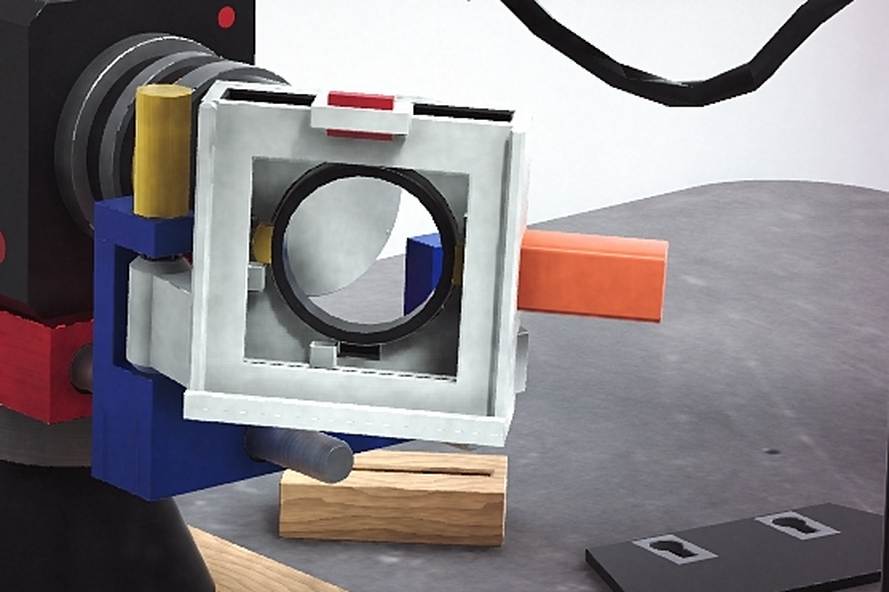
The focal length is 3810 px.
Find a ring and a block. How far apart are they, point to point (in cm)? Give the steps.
Ring: pixel (361, 343), depth ≈ 96.4 cm
Block: pixel (462, 511), depth ≈ 121.8 cm
Difference across the image ≈ 6.3 cm
Depth difference = 121.8 − 96.4 = 25.4 cm
Straight-line distance = √(difference across the image² + depth difference²) = √(6.3² + 25.4²) = 26.2 cm
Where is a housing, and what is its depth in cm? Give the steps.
Pixel: (195, 310)
Edges: (193, 249), (663, 288)
Size in pixels = √((663 − 193)² + (288 − 249)²) = 472 px
True size ≈ 11.7 cm
Distance from the camera = focal length × true size ÷ size in pixels = 3810 × 11.7 ÷ 472 = 94.4 cm
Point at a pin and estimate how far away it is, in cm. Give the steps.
Pixel: (171, 160)
Edges: (161, 218), (164, 84)
Size in pixels = √((164 − 161)² + (218 − 84)²) = 134 px
True size ≈ 3.4 cm
Distance from the camera = focal length × true size ÷ size in pixels = 3810 × 3.4 ÷ 134 = 96.7 cm
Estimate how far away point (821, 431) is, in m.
1.357
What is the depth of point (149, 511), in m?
1.111
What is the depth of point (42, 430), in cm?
109.3
